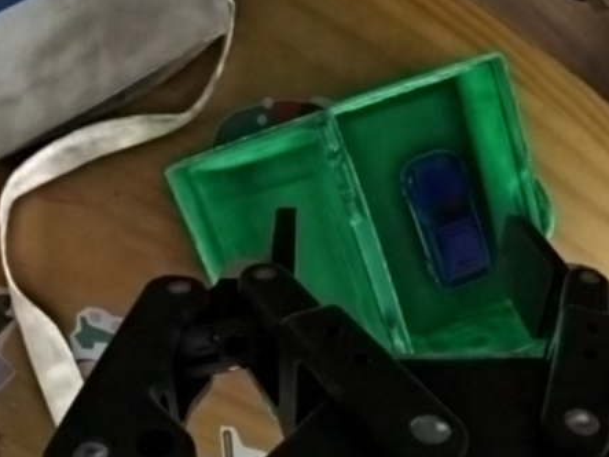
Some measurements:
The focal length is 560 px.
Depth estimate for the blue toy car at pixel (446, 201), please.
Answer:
Looks like 0.261 m.
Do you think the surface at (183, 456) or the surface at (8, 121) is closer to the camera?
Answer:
The surface at (183, 456), by the look of it.
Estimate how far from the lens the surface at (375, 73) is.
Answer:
Roughly 0.266 m.
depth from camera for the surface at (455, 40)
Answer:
I'd estimate 0.265 m.
